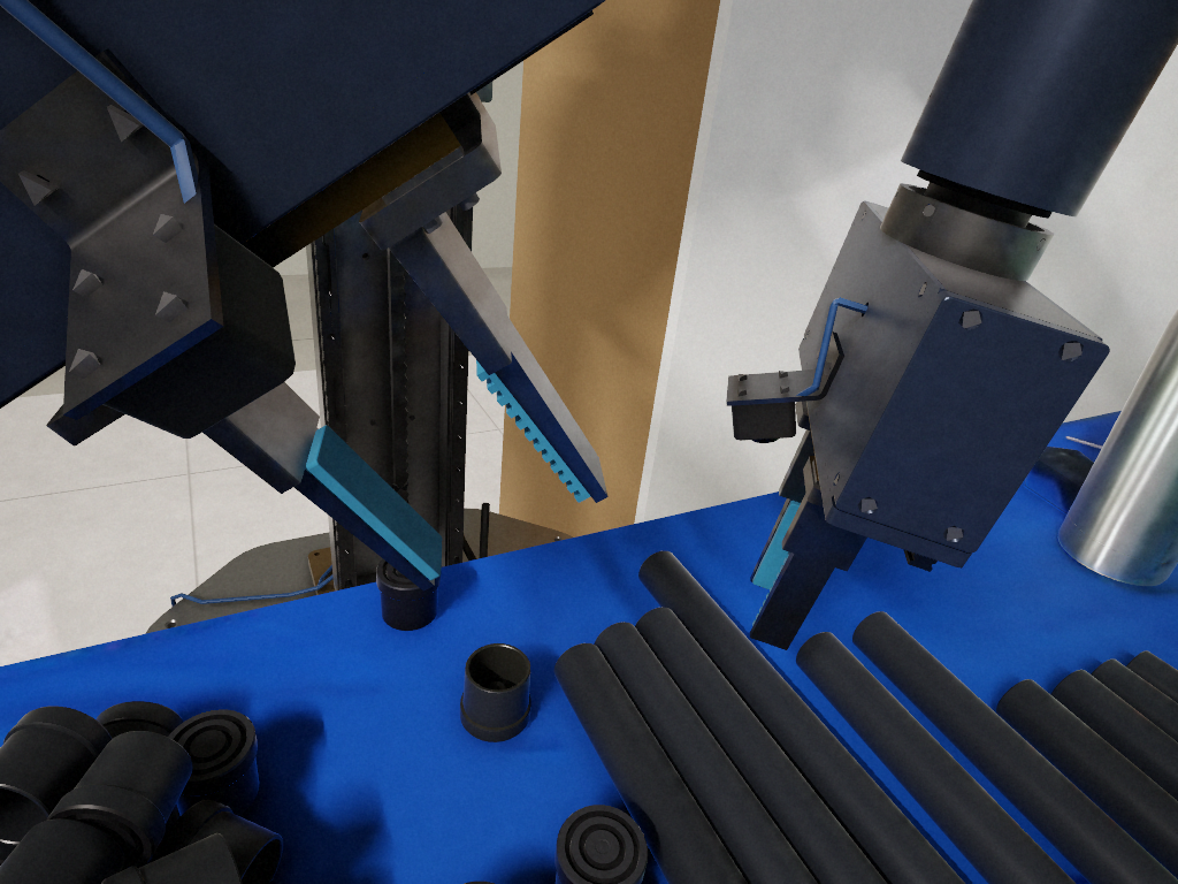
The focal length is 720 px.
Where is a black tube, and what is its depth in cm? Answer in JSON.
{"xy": [1100, 859], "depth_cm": 28.1}
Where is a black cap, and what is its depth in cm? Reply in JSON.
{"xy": [503, 691], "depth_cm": 30.9}
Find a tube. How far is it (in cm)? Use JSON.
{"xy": [888, 739], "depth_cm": 32.2}
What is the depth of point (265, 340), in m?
0.106
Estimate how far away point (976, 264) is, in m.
0.225
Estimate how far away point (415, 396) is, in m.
0.741
